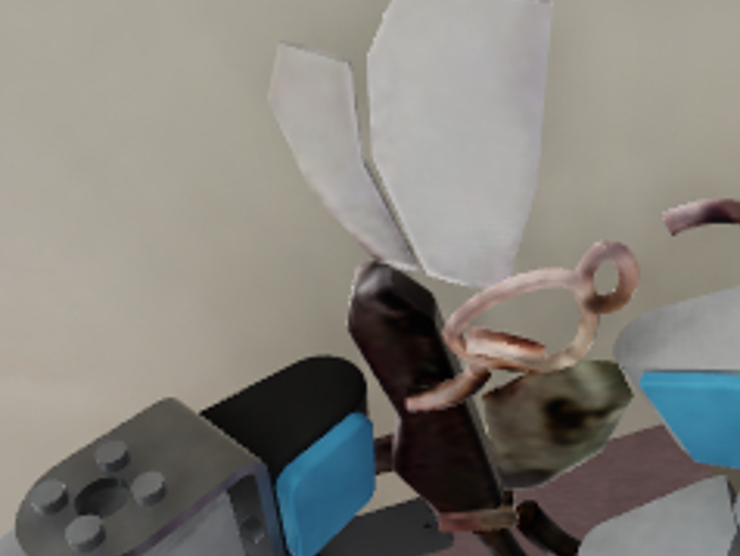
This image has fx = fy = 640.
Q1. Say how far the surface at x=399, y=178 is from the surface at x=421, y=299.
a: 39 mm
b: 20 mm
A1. b: 20 mm

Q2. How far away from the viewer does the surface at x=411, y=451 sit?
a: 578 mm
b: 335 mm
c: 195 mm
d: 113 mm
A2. d: 113 mm

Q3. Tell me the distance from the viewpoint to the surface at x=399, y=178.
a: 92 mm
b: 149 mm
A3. a: 92 mm

